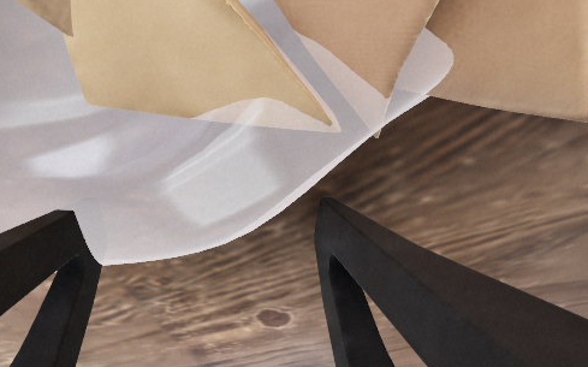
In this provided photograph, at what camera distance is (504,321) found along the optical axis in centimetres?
3.9

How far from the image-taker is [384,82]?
6.1cm

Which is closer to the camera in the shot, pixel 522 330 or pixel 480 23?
pixel 522 330

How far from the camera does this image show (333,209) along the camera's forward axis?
7.7 cm

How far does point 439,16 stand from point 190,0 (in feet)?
0.126

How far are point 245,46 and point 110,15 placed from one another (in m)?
0.021

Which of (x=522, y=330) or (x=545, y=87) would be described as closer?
(x=522, y=330)

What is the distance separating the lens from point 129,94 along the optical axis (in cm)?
5.8

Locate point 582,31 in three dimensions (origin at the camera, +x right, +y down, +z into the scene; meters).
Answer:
(0.040, -0.022, 0.059)

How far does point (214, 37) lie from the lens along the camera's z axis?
52 mm

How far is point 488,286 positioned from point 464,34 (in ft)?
0.128

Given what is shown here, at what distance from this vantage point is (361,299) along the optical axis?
0.078 metres

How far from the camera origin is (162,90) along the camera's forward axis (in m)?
0.057

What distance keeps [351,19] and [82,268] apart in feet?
0.237

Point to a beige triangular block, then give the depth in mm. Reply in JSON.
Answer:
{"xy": [174, 13], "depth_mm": 49}

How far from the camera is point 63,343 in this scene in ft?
0.205

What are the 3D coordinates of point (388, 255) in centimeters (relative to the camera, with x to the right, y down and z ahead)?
(1.3, 1.1, 5.4)
